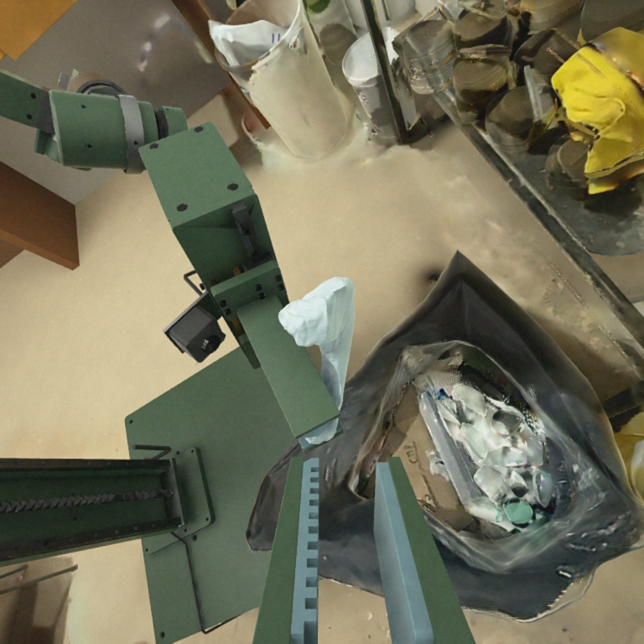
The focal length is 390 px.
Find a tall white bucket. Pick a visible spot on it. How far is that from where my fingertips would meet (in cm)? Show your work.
Where the fingertips would meet: pixel (345, 496), depth: about 10.9 cm
Tall white bucket: pixel (302, 106), depth: about 118.7 cm
Forward = object depth - fingertip depth = 118.7 - 10.9 = 107.8 cm
Right of the fingertips: about -6.6 cm
Down from the fingertips: about -69.5 cm
Total distance = sqrt(forward^2 + right^2 + down^2) = sqrt(107.8^2 + (-6.6)^2 + (-69.5)^2) = 128.4 cm
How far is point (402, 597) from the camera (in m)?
0.071
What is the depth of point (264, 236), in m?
0.208
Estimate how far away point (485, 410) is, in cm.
61.5
